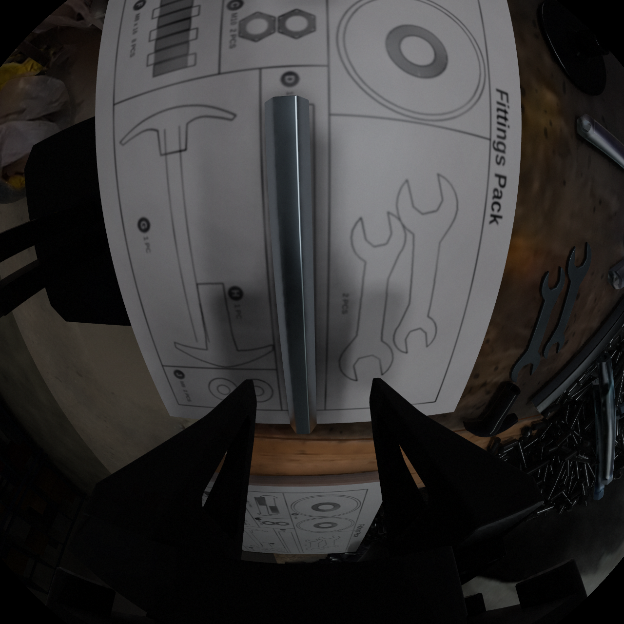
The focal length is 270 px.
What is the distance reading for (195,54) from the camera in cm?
7.8

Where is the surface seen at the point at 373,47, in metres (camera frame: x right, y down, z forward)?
(0.028, -0.119, 0.080)

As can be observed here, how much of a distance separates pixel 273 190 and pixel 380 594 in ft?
0.400

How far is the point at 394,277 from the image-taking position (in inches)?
5.31

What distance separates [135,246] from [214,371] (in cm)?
9.0

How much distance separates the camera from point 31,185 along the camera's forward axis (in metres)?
0.449

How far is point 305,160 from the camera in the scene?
0.097 m

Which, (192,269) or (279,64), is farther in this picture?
(192,269)

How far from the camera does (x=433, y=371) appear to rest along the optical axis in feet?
0.547

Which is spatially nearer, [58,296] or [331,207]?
[331,207]

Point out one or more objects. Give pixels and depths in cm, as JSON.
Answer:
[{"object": "tube", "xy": [281, 177], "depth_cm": 9.7}, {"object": "wrench", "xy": [532, 351], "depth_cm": 16.3}, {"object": "black t-shaped handle", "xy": [494, 426], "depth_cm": 18.3}]

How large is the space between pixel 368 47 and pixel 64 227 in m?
0.680

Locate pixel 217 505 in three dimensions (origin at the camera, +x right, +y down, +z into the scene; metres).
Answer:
(-0.033, 0.068, 0.076)

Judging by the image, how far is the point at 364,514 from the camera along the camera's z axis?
0.871 feet

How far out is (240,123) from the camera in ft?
0.322

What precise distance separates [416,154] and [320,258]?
0.069 metres

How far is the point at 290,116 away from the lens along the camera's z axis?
8.5 centimetres

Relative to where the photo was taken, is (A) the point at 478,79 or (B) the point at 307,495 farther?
(B) the point at 307,495
